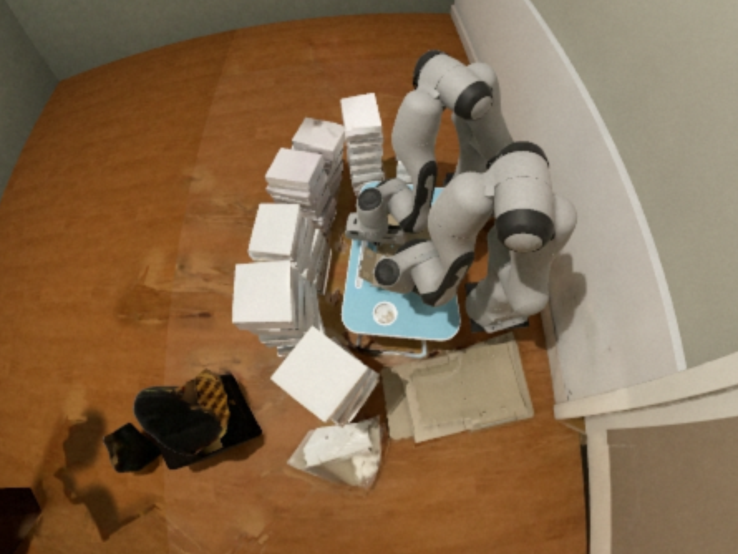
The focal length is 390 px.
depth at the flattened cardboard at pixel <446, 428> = 52 inches.
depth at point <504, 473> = 50 inches.
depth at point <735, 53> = 16 inches.
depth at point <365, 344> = 58 inches.
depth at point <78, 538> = 45 inches.
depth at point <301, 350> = 41 inches.
